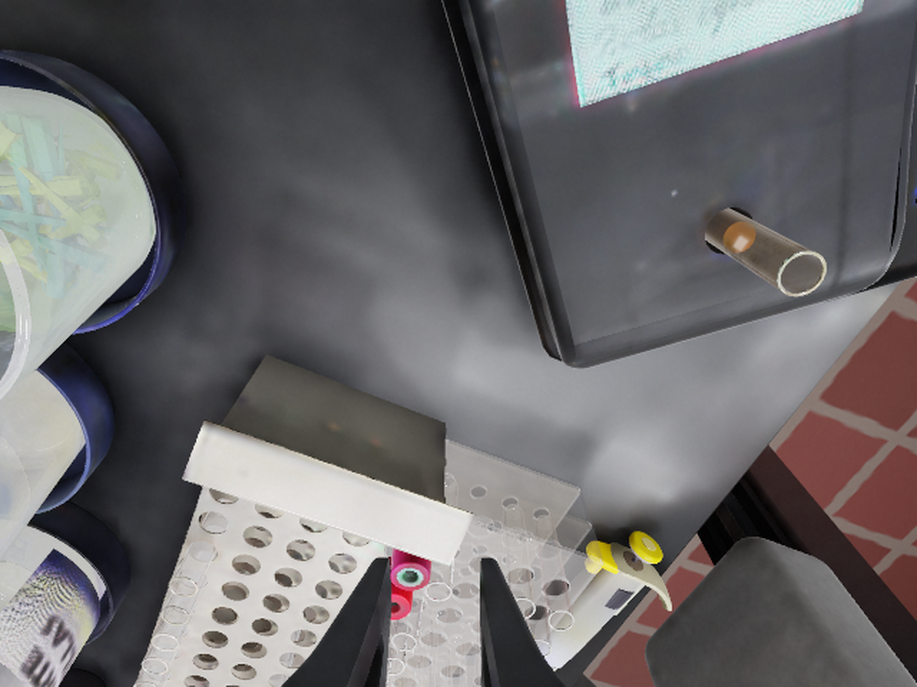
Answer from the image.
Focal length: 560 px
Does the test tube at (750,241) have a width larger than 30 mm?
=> No
